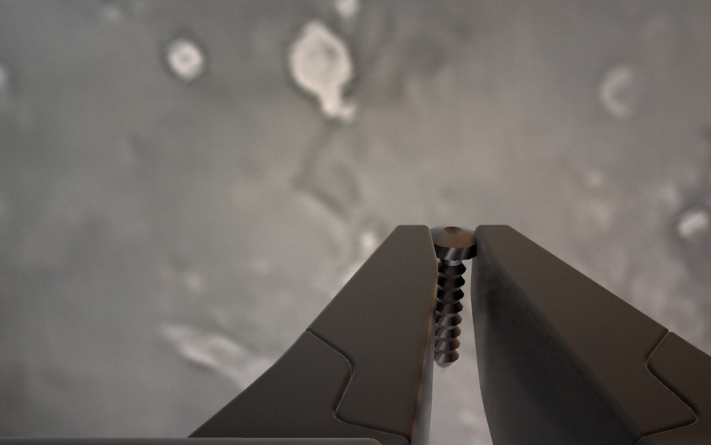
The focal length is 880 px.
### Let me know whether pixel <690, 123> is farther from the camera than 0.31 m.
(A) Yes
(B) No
B

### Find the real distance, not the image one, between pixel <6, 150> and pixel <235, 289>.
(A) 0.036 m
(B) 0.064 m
B

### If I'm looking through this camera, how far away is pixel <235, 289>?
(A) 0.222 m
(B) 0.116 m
A

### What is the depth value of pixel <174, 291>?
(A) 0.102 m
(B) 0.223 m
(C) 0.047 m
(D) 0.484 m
B

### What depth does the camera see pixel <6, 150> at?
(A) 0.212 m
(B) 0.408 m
A

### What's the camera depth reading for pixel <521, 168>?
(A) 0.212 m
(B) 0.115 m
A

